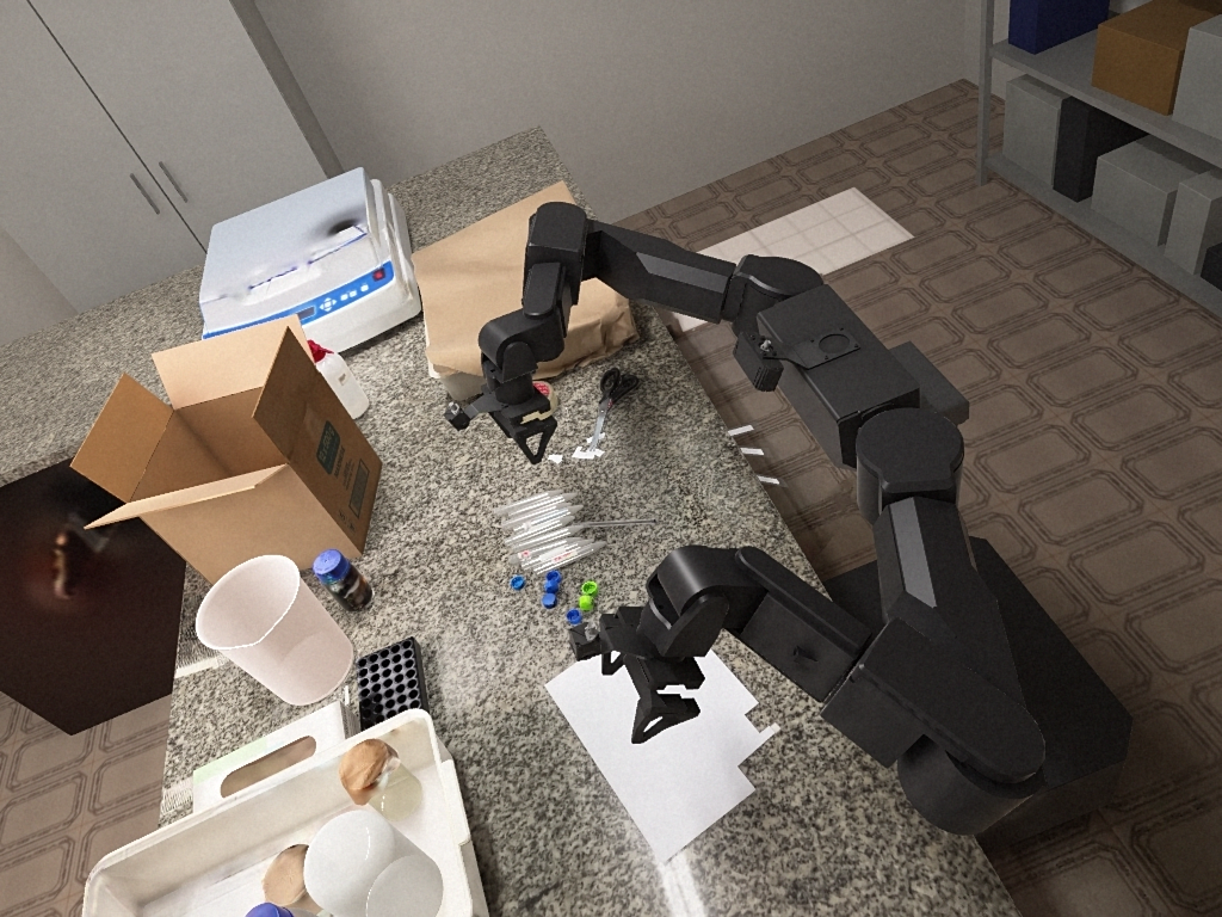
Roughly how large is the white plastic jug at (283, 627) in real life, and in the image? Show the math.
Real size ≈ 22.9 cm
Opposite edges: (218, 581), (347, 673)
Size in pixels = √((347 - 218)² + (673 - 581)²) = 158 px
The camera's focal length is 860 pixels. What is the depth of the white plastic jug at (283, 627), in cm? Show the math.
Depth = focal length · real size / size in pixels = 860 · 22.9 / 158 = 124.6 cm
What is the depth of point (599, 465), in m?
1.452
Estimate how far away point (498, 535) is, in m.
1.404
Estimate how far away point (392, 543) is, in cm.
145.8
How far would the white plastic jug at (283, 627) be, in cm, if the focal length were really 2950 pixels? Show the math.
Depth = focal length · real size / size in pixels = 2950 · 22.9 / 158 = 427.6 cm
